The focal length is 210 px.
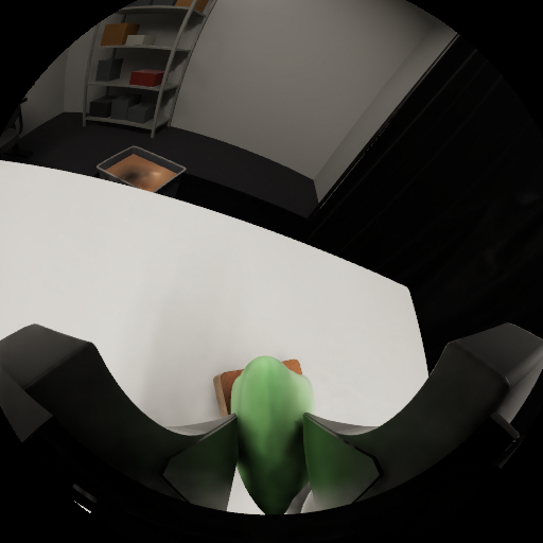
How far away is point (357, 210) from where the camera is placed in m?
1.132

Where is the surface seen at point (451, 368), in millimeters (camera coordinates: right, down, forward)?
(21, 11, 16)

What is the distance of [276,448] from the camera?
0.066m

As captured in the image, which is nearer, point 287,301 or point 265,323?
point 265,323

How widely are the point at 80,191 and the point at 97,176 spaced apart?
4.639 feet

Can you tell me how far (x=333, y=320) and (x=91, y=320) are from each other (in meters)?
0.333

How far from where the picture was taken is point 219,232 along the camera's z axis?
309mm

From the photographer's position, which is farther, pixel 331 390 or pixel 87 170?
pixel 87 170

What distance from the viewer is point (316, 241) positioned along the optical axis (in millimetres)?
1512

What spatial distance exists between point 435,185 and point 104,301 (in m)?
1.061

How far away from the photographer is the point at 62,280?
161 mm

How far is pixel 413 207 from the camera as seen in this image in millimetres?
740

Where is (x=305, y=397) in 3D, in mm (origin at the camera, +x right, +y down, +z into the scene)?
(20, 72, 104)

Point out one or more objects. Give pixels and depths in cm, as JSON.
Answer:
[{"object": "crate", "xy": [172, 189], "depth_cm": 113.6}, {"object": "green block", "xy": [263, 407], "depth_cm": 7.4}]

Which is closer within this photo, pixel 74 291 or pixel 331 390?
pixel 74 291

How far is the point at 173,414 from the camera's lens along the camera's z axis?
0.158 metres

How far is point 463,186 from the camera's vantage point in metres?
0.517

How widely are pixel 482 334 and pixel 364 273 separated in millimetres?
449
